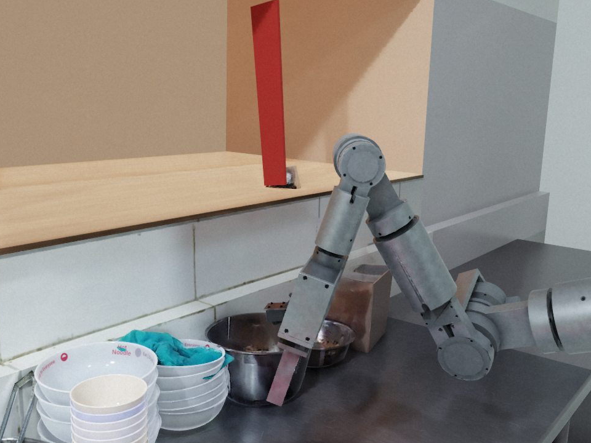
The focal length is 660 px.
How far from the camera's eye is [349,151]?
2.592 ft

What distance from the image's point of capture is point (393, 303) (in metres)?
1.804

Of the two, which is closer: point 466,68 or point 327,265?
point 327,265

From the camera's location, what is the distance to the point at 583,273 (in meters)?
2.168

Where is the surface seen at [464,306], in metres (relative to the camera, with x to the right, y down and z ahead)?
(0.240, 0.120, 0.920)

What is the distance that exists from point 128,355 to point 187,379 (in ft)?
0.332

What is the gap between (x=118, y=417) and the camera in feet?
2.614

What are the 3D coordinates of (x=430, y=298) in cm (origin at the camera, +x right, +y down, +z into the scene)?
(17.8, 10.2, 85.6)

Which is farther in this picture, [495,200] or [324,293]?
[495,200]

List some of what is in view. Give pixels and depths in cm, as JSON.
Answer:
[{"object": "small cream bowl", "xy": [87, 400], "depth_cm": 85.3}]

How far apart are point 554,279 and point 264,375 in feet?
4.223

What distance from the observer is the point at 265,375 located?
115.9 centimetres

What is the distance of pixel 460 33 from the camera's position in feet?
6.869

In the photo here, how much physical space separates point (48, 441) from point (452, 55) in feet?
5.388

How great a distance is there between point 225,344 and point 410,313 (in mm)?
618

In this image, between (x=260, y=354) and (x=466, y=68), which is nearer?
(x=260, y=354)

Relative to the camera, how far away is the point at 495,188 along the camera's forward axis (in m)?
2.543

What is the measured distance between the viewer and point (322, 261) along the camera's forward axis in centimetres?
81.2
